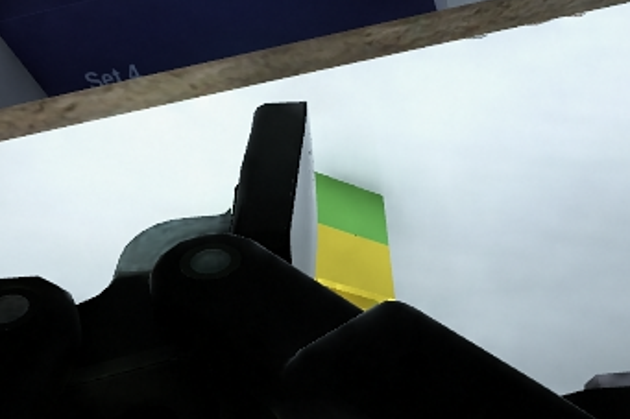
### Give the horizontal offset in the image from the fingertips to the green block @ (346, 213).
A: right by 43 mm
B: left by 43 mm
B: left by 43 mm

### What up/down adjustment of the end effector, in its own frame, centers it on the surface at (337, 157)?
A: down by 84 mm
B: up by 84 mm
A: down by 84 mm

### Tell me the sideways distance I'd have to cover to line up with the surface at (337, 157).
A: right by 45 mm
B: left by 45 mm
B: left by 45 mm

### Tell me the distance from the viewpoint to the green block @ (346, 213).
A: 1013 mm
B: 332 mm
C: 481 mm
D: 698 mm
B: 332 mm

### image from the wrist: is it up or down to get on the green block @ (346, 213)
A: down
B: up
A: down

